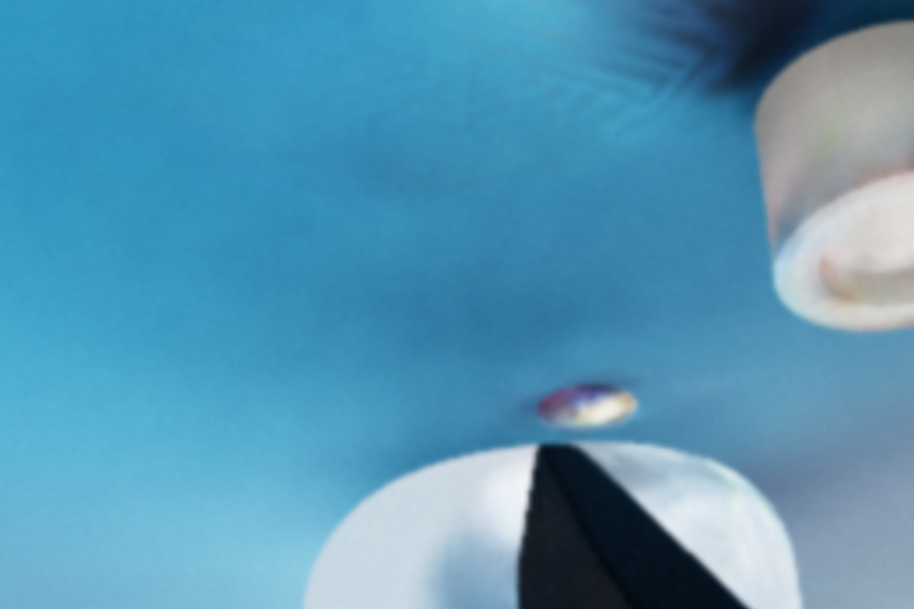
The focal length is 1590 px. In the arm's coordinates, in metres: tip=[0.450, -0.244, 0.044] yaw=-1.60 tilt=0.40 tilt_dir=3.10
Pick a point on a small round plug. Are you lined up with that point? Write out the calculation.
Small round plug: at (866, 243)
Where the gripper would land: (222, 108)
Error right in the picture ≈ 0.054 m
Error up in the picture ≈ 0.001 m
Picture right, in the arm's axes = (cos(yaw), sin(yaw)) = (cos(-1.60), sin(-1.60)) = (-0.029, -1.000)
Picture up, in the arm's axes = (-sin(yaw), cos(yaw)) = (1.000, -0.029)
Move = error right × picture right + error up × picture up = 0.054 × (-0.029, -1.000) + 0.001 × (1.000, -0.029) = (-0.001, -0.054) m
Target = tip + move = (0.450, -0.244) + (-0.001, -0.054) = (0.449, -0.298) m
Distance to move = √((-0.001)² + (-0.054)²) = 0.054 m
Lined up (within 0.02 m)? 0.054 ≥ 0.02, so no
